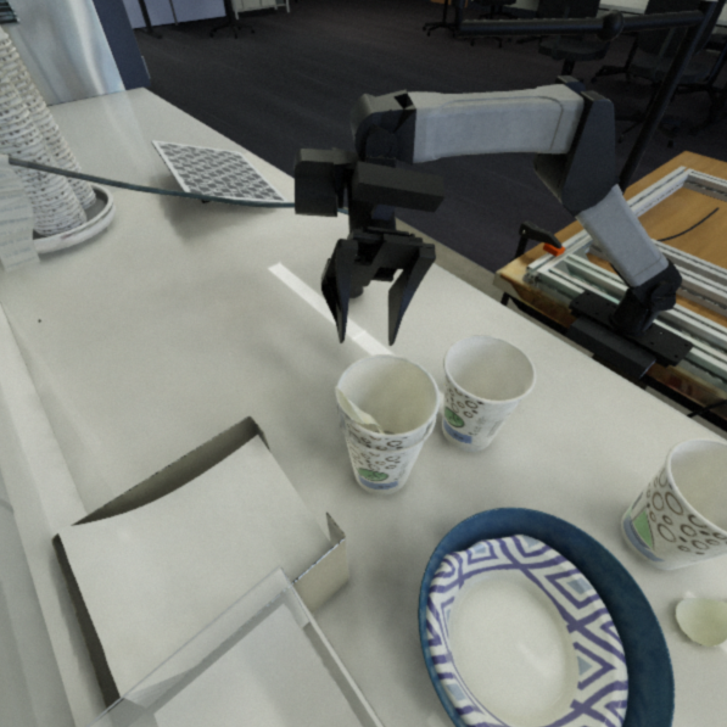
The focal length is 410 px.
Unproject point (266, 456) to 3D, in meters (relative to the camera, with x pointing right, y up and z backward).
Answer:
(-0.085, -0.081, -0.359)

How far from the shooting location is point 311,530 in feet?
1.05

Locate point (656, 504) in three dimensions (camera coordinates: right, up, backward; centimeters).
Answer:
(24.7, -11.9, -34.6)

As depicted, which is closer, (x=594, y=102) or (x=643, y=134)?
(x=594, y=102)

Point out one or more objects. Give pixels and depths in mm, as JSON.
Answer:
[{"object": "blue bowl", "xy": [642, 642], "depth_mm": 305}, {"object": "cream spoon", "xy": [692, 615], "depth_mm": 359}, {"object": "patterned paper bowl", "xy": [535, 609], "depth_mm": 356}]

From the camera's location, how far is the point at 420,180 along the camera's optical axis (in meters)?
0.41

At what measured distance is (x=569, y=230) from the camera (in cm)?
101.6

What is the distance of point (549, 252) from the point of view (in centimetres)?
88.4

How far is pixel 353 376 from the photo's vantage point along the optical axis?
1.237 ft

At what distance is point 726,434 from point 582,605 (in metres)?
1.61

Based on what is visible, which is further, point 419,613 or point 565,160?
point 565,160

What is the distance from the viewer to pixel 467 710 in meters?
0.28

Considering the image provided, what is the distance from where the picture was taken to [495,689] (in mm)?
314

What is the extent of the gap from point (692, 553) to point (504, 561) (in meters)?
0.15

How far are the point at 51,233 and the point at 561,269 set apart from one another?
975 mm

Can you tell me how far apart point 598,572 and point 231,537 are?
0.30m

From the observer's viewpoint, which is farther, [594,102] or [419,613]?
[594,102]

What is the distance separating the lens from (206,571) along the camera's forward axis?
0.998 ft
